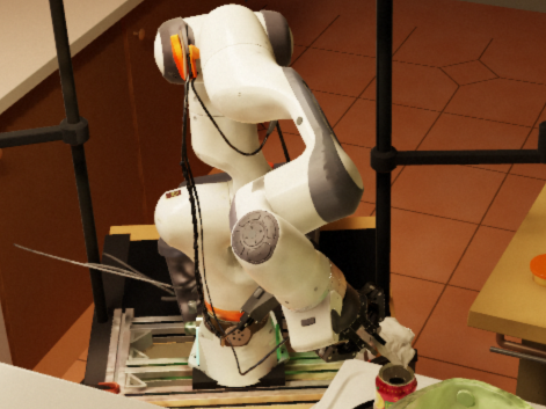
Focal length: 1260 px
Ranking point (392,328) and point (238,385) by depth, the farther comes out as point (238,385).
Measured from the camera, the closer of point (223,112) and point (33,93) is point (223,112).
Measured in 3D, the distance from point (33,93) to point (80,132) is 0.9 metres.
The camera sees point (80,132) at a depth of 2.3 metres.
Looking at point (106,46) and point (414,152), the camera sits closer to point (414,152).
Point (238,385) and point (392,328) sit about 0.5 metres from each other.
